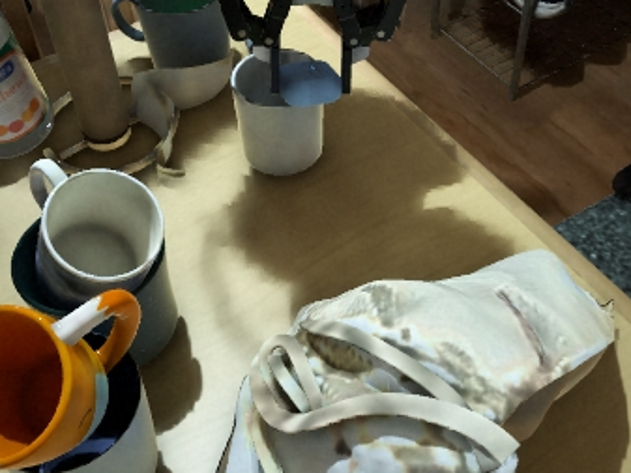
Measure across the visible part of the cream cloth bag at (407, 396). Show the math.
True size ≈ 20.9 cm
Edges: (238, 396), (561, 396)
Apparent size = 561 − 238 = 323 px
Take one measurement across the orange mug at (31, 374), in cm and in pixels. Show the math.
True size ≈ 8.2 cm
Edges: (25, 308), (41, 463)
Apparent size = √((41 − 25)² + (463 − 308)²) = 156 px
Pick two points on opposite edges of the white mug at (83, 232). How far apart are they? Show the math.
True size ≈ 7.8 cm
Edges: (39, 236), (164, 227)
Apparent size = √((164 − 39)² + (236 − 227)²) = 125 px
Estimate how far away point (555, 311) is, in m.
0.518
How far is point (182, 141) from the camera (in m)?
0.781
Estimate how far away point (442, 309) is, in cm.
48.7
